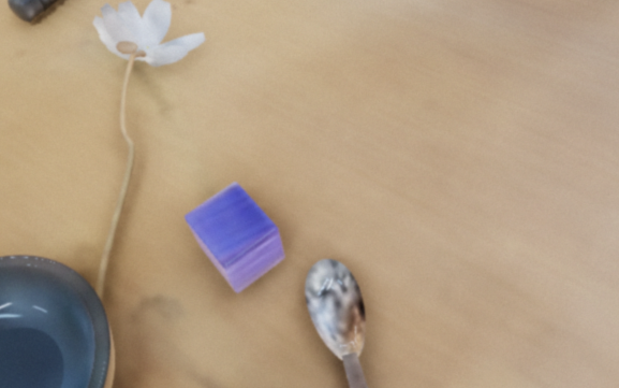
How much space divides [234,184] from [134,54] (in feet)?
0.371

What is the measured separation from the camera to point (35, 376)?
195 mm

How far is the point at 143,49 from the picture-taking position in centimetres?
28.6

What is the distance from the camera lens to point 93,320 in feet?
0.611

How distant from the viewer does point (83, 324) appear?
7.82 inches

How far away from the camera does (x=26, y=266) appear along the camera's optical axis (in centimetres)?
20.1

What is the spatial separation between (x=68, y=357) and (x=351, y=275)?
116mm

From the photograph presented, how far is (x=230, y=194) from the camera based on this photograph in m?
0.218

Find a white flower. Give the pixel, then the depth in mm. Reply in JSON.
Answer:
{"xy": [146, 32], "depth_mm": 284}

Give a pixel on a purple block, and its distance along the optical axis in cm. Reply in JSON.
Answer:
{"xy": [234, 239], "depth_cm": 20.6}

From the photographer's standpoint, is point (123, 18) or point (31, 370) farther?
point (123, 18)

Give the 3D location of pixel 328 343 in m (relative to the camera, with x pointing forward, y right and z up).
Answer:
(0.204, 0.008, -0.059)

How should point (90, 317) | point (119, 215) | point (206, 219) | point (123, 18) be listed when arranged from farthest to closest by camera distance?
point (123, 18)
point (119, 215)
point (206, 219)
point (90, 317)

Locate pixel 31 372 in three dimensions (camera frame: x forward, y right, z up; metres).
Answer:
(0.196, -0.106, -0.068)

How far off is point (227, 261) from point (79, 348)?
0.065 meters

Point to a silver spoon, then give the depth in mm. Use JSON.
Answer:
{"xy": [327, 288], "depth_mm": 220}

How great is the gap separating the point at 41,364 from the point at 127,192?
0.085 meters

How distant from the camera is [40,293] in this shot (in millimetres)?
207

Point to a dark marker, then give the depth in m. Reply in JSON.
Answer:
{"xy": [25, 9], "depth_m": 0.320}

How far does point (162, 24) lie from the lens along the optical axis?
11.30 inches
